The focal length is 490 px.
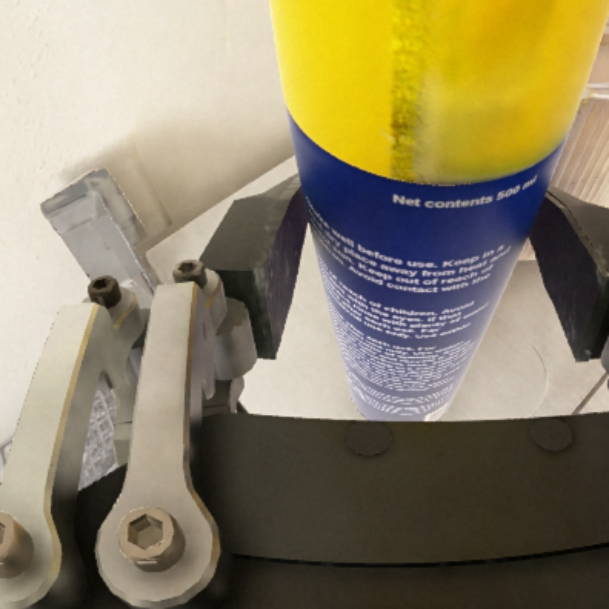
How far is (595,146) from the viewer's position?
0.521 feet

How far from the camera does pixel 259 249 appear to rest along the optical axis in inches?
3.34

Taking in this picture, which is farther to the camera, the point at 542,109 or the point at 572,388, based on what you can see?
the point at 572,388

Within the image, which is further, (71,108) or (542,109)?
(71,108)

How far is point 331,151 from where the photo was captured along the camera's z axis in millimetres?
76

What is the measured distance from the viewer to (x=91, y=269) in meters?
0.331

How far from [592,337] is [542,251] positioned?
0.103 feet

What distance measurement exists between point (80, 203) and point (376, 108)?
26.1 cm

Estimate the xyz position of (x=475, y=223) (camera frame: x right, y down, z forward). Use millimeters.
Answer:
(30, -14, 81)

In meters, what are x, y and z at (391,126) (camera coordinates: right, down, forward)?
(0.012, -0.024, 0.063)

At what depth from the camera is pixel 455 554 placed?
1.46 inches

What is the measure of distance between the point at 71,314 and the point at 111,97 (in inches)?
10.11

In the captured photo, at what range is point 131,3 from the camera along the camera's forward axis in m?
0.228

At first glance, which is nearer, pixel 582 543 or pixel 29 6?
pixel 582 543

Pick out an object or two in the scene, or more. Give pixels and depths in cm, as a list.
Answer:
- blue spray can (402, 360): 14.5 cm

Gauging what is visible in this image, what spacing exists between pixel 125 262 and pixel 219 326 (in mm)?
297

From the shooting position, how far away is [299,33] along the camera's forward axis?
0.196 ft

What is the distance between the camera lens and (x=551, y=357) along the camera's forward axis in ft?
0.899
